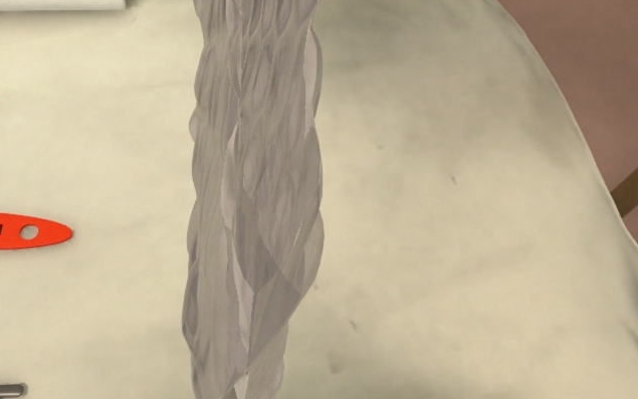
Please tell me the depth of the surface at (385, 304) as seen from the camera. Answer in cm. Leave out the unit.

32.9

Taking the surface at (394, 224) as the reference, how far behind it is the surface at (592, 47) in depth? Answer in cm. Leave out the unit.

126.8

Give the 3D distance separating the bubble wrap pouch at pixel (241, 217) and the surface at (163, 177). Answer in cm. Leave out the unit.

32.0

